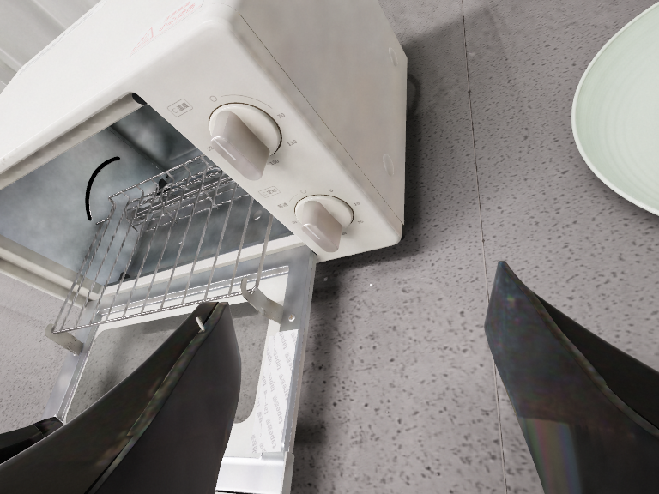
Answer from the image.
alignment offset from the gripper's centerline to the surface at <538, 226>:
right: 4.9 inches, down: 2.1 inches
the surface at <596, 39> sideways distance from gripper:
right: 7.6 inches
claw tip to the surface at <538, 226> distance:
7.9 inches
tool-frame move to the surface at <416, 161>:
right: 2.6 inches, down: 1.9 inches, forward: 10.1 inches
